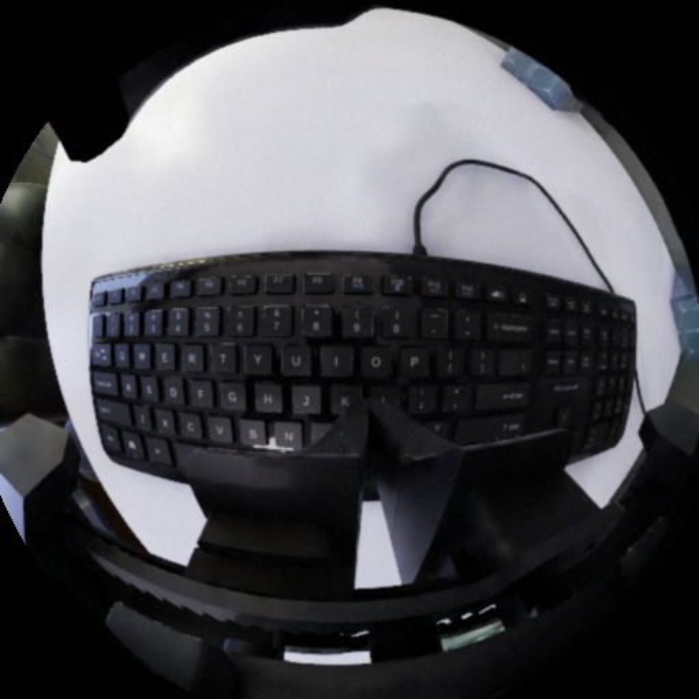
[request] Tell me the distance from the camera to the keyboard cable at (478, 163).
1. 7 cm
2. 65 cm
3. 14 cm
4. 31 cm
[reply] 3
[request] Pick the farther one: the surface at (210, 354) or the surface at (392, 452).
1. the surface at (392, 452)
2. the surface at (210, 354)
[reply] 2
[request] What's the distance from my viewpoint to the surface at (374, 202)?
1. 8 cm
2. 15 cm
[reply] 2
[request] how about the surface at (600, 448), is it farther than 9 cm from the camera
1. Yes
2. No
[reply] 1
